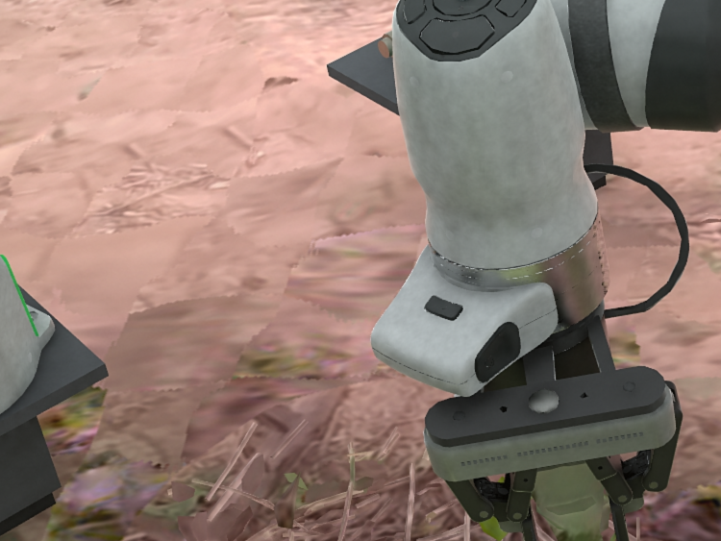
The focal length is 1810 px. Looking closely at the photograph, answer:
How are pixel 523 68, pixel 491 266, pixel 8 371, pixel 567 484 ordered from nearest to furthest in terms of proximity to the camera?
pixel 523 68 < pixel 491 266 < pixel 567 484 < pixel 8 371

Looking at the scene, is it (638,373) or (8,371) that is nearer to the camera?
(638,373)

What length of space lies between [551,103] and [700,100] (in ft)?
0.299

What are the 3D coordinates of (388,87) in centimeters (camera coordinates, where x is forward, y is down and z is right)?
(162.7, -16.5, 2.6)

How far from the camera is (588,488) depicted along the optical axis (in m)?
1.027

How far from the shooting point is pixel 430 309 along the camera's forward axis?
89.9cm

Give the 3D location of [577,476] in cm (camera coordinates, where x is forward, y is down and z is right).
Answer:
(103.1, 11.7, 12.3)

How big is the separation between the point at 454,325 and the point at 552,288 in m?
0.052

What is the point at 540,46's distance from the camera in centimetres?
83.1

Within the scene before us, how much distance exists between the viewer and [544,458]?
0.891 m

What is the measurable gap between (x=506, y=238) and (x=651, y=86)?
0.107 meters

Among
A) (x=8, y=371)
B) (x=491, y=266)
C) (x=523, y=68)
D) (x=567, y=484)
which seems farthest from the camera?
(x=8, y=371)

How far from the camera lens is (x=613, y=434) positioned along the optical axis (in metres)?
0.881

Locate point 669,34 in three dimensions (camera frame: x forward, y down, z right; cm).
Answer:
(87.9, -11.5, 15.1)

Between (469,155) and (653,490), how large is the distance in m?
0.263

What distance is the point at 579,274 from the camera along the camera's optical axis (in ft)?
2.941

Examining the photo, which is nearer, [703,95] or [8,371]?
[703,95]

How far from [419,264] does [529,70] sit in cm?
13.9

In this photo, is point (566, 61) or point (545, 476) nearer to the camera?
point (566, 61)

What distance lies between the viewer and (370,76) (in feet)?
5.410

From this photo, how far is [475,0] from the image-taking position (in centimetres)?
83.7

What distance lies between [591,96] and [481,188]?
0.299ft

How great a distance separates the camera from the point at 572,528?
102.7cm
